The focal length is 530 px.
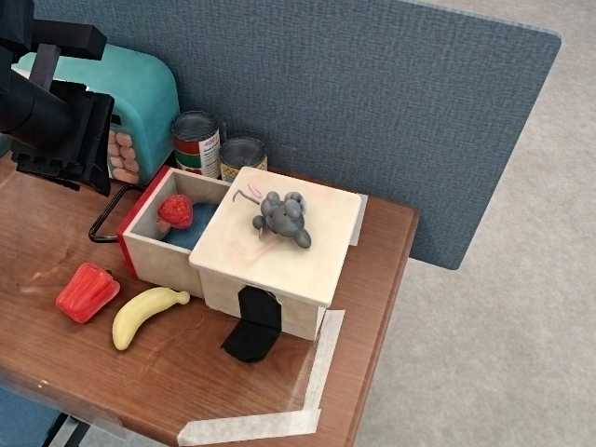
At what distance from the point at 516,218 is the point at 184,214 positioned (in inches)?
50.91

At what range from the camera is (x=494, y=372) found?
129.7 cm

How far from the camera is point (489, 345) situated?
52.99 inches

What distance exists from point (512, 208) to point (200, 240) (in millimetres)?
1350

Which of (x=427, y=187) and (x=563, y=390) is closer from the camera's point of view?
(x=427, y=187)

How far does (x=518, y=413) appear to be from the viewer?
1234mm

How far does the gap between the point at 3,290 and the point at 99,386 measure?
0.183 metres

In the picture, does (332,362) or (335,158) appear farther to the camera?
(335,158)

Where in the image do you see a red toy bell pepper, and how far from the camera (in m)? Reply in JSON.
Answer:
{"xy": [85, 302], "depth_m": 0.581}

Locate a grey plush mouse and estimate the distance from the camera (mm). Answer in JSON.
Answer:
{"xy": [284, 213], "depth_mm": 536}

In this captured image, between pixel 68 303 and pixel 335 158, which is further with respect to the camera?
pixel 335 158

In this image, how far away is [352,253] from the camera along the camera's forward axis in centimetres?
67.9

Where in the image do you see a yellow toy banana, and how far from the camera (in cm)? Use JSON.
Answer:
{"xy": [147, 299], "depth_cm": 59.4}

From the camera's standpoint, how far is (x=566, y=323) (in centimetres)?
139.4

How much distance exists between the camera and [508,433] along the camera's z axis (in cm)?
120.3

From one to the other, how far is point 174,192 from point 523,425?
1.009 metres

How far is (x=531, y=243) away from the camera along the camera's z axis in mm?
1567

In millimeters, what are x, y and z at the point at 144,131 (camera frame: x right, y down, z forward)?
(-193, -116, 664)

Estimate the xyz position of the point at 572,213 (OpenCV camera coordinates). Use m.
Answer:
(0.858, -0.031, 1.650)

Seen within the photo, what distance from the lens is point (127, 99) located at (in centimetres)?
63.7
